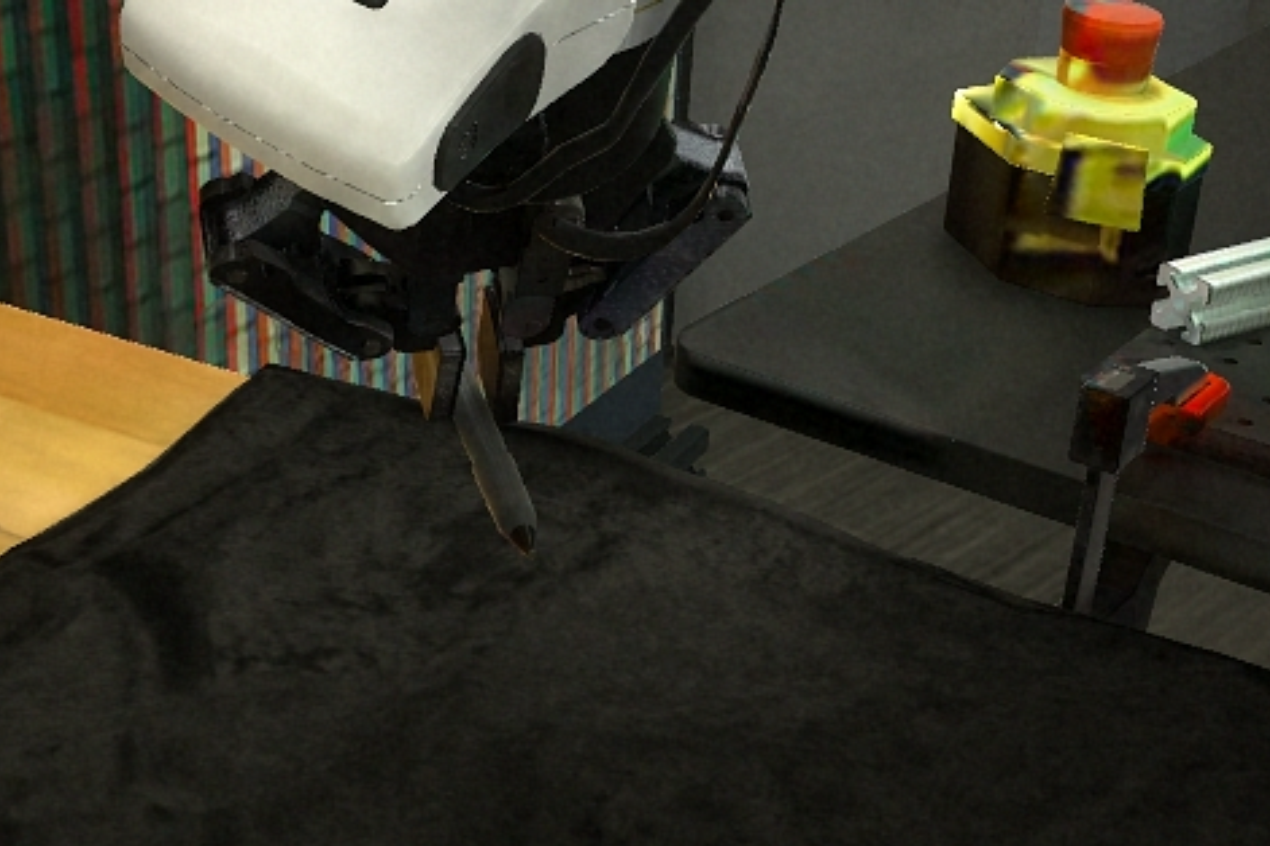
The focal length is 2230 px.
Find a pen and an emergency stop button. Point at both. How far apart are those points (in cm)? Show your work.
Pen: at (502, 507), depth ≈ 54.3 cm
Emergency stop button: at (1090, 211), depth ≈ 90.2 cm
Difference across the image ≈ 25.0 cm
Depth difference = 90.2 - 54.3 = 35.9 cm
Straight-line distance = sqrt(difference across the image^2 + depth difference^2) = sqrt(25.0^2 + 35.9^2) = 43.7 cm
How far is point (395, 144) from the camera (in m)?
0.382
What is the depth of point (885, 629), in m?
0.699
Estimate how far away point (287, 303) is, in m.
0.521
